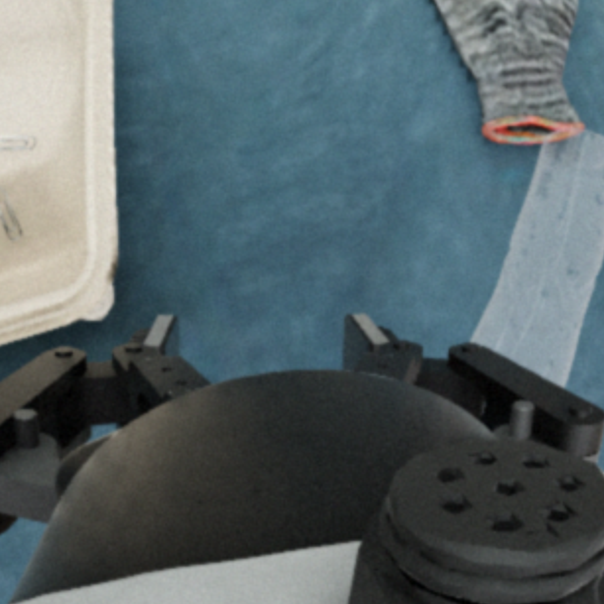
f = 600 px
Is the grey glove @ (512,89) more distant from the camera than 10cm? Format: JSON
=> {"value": true}
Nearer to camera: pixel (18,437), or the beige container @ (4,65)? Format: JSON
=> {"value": "pixel (18,437)"}
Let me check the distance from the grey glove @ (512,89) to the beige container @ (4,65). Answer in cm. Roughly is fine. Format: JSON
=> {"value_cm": 30}
